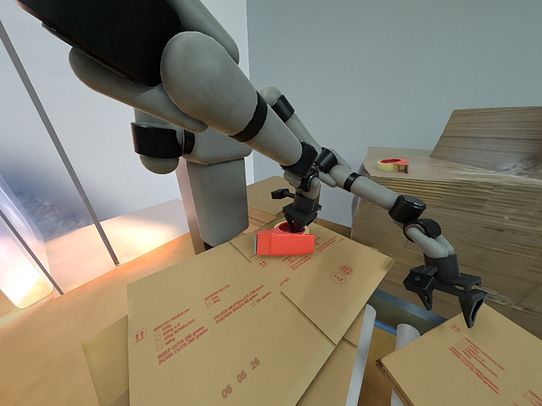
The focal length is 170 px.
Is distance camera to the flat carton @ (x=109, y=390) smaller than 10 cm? No.
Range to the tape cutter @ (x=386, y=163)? 87.1 cm.
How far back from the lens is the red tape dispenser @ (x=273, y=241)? 42.1 cm.
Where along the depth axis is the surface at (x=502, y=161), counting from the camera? 80.2 cm.
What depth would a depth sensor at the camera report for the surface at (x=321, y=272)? 38.7 cm.
